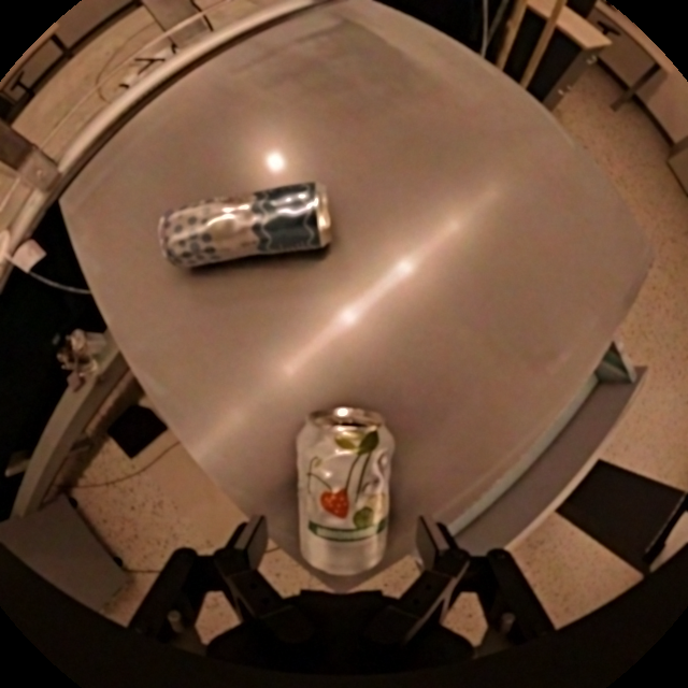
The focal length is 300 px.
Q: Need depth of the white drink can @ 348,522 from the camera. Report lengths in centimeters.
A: I'd estimate 16.9 cm.
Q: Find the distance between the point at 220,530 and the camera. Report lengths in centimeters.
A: Looks like 105.8 cm.
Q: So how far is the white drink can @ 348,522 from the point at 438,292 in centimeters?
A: approx 19.0 cm
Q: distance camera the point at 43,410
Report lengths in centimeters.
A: 67.6 cm from the camera.
